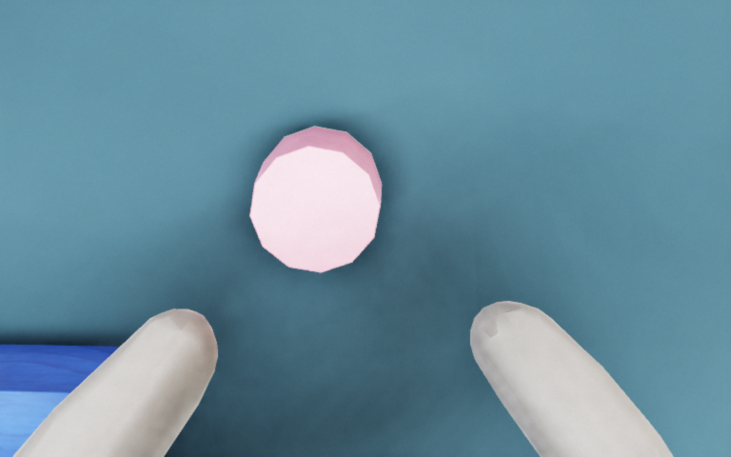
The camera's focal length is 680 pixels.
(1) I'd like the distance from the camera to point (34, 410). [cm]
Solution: Approx. 13.9 centimetres
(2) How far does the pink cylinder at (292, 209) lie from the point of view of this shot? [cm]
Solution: Approx. 12.9 centimetres
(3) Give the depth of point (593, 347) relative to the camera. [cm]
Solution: Approx. 16.2 centimetres
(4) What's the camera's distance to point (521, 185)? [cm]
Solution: Approx. 15.1 centimetres
